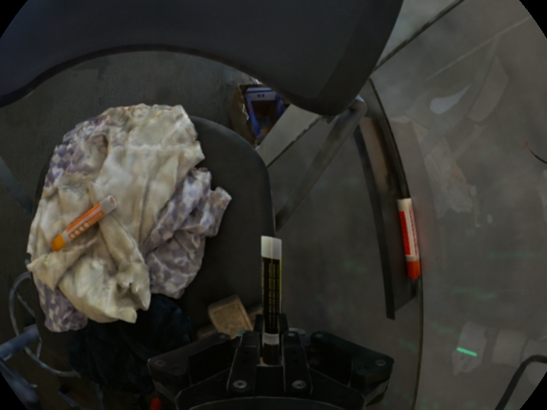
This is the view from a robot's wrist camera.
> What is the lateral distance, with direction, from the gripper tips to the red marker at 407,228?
right by 20.3 centimetres
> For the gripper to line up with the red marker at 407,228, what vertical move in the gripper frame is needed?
up by 7.8 centimetres
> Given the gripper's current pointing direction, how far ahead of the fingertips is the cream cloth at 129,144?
9.4 centimetres
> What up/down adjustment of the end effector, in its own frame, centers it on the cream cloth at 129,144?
up by 20.6 centimetres
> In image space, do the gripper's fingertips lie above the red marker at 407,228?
nope
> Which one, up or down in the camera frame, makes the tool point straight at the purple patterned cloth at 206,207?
up
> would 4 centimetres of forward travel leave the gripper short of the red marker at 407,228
yep
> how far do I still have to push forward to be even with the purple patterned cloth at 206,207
14.8 centimetres
